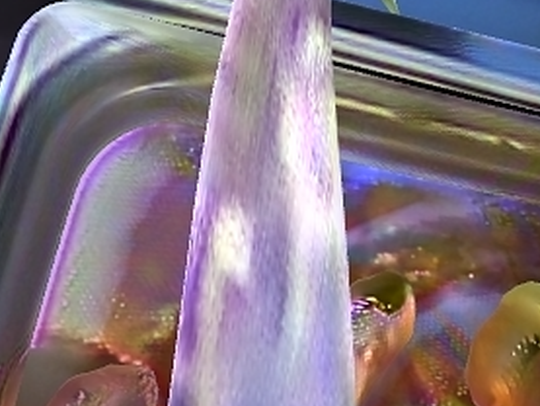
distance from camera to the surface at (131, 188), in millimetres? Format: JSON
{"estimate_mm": 241}
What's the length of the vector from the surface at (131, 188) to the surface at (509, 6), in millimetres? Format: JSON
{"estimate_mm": 149}
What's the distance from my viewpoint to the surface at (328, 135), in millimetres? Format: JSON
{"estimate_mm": 115}
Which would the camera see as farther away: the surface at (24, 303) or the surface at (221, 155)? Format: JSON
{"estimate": "surface at (24, 303)"}
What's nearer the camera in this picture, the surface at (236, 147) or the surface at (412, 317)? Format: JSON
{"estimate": "surface at (236, 147)"}
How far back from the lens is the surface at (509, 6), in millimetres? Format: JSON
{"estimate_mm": 290}
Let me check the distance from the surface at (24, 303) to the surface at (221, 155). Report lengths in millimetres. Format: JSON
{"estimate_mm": 127}
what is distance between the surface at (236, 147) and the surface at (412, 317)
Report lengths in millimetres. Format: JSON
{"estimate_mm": 129}
